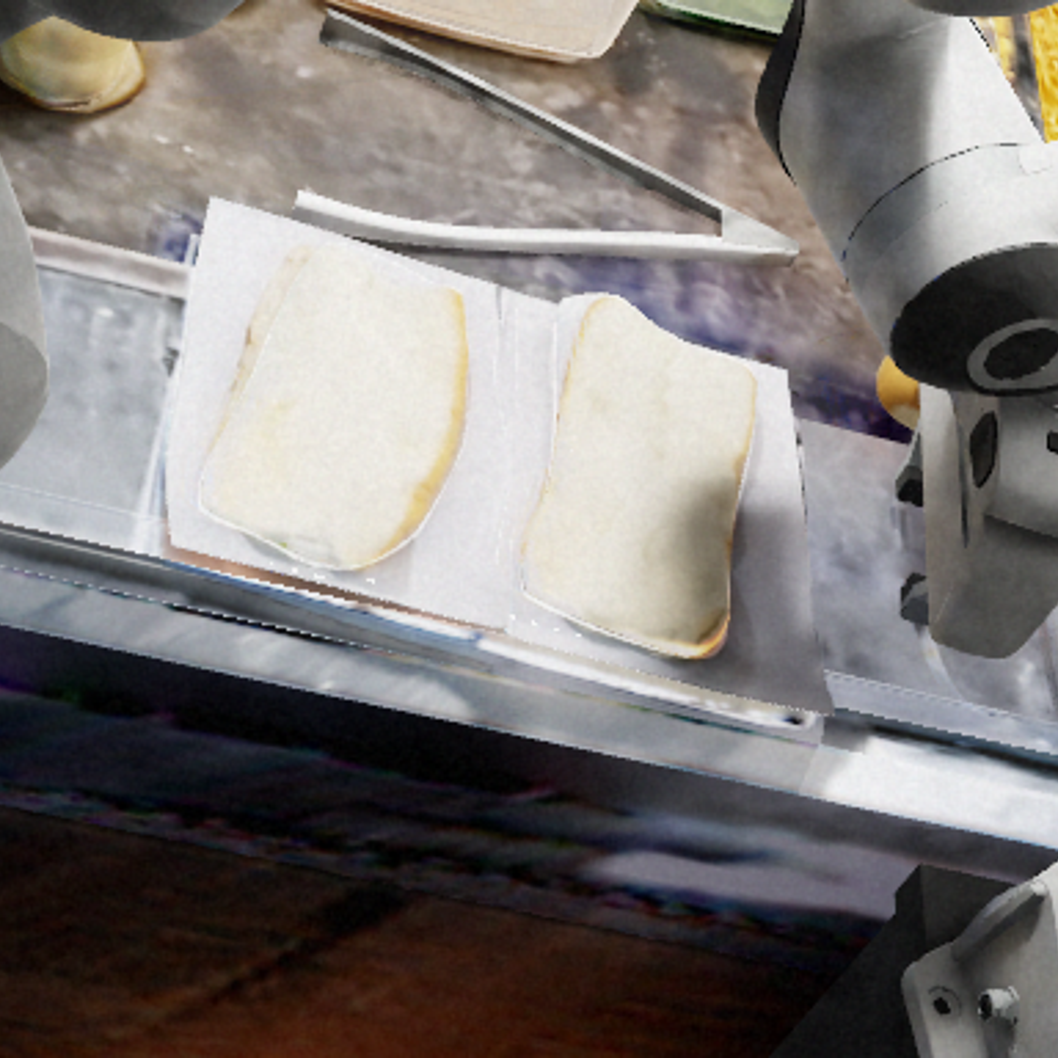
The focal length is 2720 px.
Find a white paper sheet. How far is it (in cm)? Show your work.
Position in the image: (232, 320)
Edge pixels: (179, 369), (509, 451)
Span in pixels = √((509 − 179)² + (451 − 369)²) = 340 px
Actual span ≈ 16.0 cm
Depth = focal length × actual span / span in pixels = 2720 × 16.0 / 340 = 128.0 cm
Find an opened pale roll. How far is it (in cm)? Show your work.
Position in the image: (318, 433)
Edge pixels: (256, 365), (456, 459)
Span in pixels = √((456 − 256)² + (459 − 365)²) = 221 px
Actual span ≈ 10.3 cm
Depth = focal length × actual span / span in pixels = 2720 × 10.3 / 221 = 126.8 cm
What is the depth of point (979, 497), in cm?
115.3
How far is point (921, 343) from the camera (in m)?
1.071
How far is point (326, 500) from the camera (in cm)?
120.3
